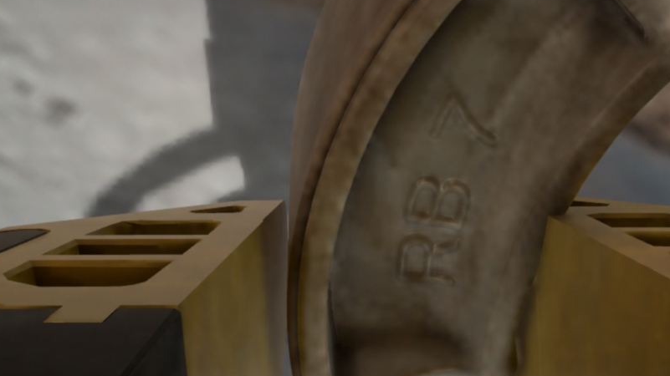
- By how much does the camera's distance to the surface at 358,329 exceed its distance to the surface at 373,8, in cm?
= 2.8
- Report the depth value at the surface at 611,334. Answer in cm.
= 7.8
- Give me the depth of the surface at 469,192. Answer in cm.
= 10.2
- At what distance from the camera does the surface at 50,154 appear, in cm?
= 19.3
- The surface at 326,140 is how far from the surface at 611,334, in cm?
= 3.0
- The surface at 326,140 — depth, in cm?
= 8.8
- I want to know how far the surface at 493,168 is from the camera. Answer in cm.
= 10.0
